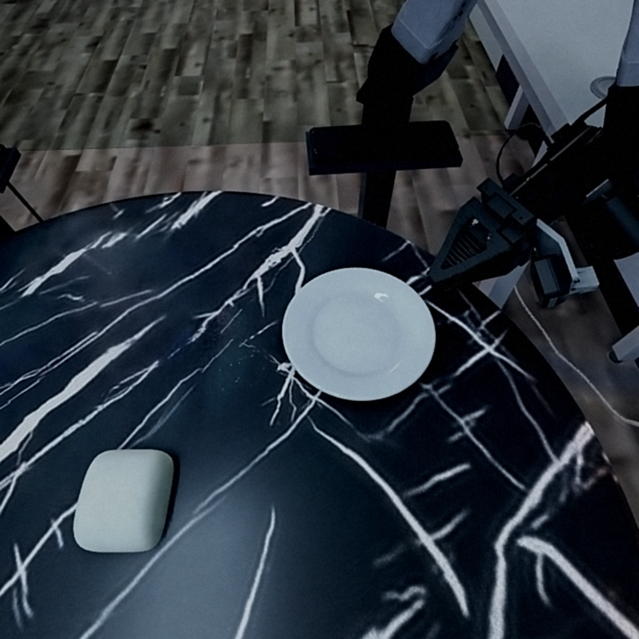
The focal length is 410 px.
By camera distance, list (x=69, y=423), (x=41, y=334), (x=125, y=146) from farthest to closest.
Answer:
(x=125, y=146) → (x=41, y=334) → (x=69, y=423)

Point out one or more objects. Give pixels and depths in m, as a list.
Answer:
- white plate [366, 350]: 0.417 m

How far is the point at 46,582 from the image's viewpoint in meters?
0.32

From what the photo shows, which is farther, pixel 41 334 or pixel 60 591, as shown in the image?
pixel 41 334

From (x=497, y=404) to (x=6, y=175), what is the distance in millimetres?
676

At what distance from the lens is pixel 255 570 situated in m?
0.32

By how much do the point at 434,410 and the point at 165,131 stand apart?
1854 mm

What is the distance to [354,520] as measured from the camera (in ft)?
1.11

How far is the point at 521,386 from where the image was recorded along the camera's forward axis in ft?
1.31

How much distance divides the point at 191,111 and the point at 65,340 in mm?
1774

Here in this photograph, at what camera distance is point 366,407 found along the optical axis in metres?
0.39

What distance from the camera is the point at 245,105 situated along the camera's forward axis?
6.253 ft

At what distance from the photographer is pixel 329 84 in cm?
199.5

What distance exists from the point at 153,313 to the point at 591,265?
1.45 metres

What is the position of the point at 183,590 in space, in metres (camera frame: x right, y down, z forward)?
(-0.104, 0.207, 0.316)

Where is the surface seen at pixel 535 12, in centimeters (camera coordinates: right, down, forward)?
(37.6, -53.4, 72.0)

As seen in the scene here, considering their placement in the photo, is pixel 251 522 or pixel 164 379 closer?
pixel 251 522

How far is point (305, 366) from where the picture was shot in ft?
1.31
